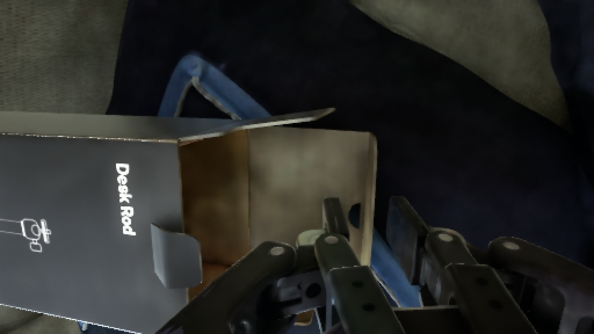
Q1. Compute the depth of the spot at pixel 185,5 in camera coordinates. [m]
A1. roughly 0.243 metres

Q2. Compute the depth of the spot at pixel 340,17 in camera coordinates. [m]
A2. roughly 0.240 metres

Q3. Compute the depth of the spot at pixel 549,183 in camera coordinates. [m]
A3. roughly 0.206 metres

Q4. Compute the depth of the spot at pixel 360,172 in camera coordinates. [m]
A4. roughly 0.178 metres

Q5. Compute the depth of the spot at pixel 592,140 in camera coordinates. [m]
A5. roughly 0.191 metres

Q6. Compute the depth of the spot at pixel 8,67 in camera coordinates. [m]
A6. roughly 0.300 metres

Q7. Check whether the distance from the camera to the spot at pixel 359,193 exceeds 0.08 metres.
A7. yes

